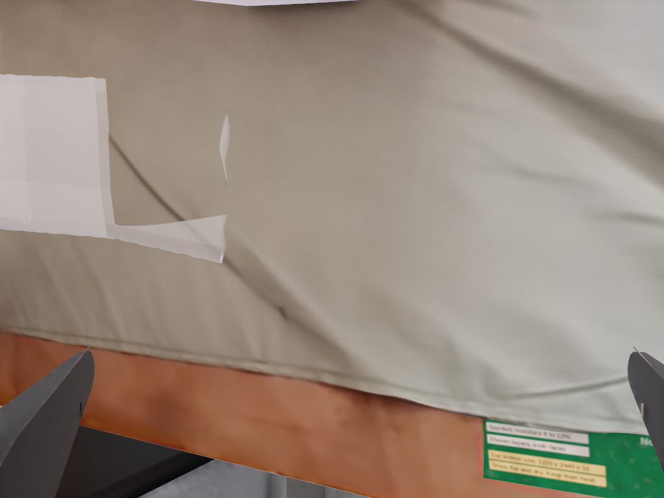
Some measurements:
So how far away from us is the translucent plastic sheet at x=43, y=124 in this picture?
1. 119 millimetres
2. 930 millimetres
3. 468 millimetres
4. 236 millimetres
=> 3
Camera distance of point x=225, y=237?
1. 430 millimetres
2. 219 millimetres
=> 1
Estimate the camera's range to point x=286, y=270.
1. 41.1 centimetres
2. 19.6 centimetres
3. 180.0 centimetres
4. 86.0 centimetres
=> 1
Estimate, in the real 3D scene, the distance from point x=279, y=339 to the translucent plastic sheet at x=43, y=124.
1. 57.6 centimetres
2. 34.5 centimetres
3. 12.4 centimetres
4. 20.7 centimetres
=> 4
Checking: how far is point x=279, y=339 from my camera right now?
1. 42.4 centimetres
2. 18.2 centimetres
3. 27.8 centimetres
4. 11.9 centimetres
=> 1
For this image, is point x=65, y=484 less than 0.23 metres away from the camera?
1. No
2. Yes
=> 1
